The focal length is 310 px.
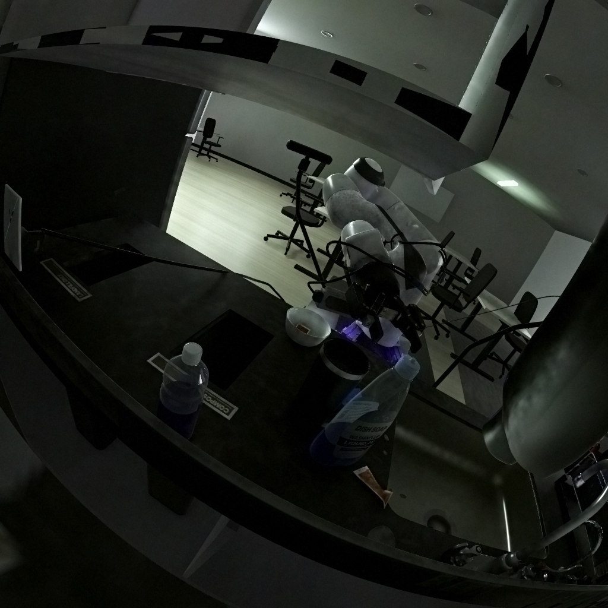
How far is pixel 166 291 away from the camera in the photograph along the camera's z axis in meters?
0.696

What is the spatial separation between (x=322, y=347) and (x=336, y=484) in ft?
0.774

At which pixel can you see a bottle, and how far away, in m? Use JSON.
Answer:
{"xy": [339, 449], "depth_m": 0.450}

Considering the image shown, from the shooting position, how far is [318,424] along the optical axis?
1.745 feet

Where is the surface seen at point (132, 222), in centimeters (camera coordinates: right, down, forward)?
(-58.1, -27.7, 91.3)

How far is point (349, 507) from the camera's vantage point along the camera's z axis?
0.421 metres

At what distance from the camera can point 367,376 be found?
758 mm

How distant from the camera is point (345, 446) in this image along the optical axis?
1.462ft

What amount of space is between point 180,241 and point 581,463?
1.475 m

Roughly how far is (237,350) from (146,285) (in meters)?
0.341

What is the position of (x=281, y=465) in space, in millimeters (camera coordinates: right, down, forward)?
(-36, 259, 448)

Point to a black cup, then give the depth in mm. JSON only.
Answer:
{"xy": [347, 367], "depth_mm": 538}

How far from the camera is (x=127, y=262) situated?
908 millimetres

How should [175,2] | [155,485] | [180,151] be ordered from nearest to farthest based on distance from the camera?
1. [175,2]
2. [155,485]
3. [180,151]

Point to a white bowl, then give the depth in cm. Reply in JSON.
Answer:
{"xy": [300, 313], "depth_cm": 80.3}

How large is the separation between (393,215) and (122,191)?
3.023 feet

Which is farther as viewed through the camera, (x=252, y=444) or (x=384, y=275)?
(x=384, y=275)

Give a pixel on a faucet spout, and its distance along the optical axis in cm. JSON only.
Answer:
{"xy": [540, 544], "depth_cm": 29.1}

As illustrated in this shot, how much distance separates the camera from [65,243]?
2.146ft

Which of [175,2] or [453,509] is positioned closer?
[175,2]

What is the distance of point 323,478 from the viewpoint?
0.455m
